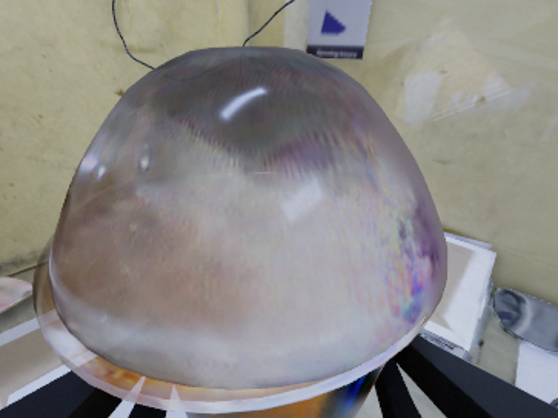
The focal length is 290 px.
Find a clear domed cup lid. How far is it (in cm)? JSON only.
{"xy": [245, 222], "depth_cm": 3.6}
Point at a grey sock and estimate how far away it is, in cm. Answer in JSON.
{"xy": [524, 321], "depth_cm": 35.7}
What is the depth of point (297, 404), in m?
0.064
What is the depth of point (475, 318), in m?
0.307
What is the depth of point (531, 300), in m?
0.389
